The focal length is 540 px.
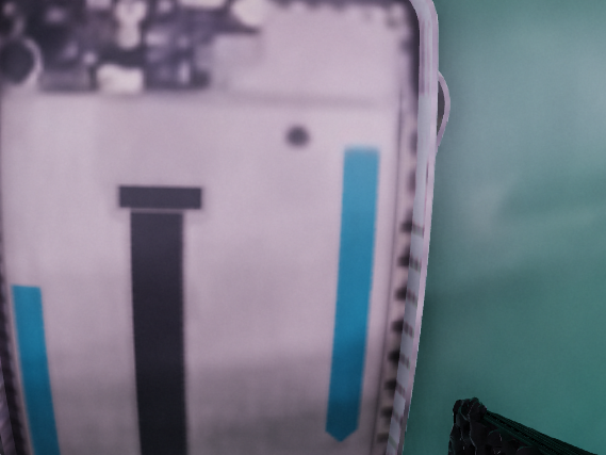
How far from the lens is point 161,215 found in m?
0.084

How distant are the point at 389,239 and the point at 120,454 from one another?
2.50 inches

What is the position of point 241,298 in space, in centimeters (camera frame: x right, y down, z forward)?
(-1.0, 1.2, 8.9)

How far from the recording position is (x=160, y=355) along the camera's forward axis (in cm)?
8.9

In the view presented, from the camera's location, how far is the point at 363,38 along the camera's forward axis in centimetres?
8.4

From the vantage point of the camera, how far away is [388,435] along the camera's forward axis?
10.0 centimetres

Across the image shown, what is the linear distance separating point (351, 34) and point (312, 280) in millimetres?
41

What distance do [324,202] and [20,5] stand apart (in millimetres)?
60

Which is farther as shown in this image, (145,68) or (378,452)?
(378,452)

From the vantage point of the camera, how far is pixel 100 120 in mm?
80

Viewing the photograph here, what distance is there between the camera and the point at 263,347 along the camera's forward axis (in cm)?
9.2

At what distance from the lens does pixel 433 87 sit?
0.083 meters

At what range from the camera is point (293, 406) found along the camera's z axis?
95mm

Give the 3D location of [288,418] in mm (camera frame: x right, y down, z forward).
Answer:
(-2, 35, 96)

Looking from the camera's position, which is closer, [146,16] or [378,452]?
[146,16]

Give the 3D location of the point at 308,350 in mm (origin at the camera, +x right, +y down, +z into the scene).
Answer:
(1, 21, 93)

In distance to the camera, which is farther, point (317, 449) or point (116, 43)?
point (317, 449)

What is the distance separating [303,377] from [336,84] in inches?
2.00

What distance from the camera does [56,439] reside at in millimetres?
90

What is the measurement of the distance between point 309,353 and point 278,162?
3.4 cm

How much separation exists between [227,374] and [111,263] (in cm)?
2.8
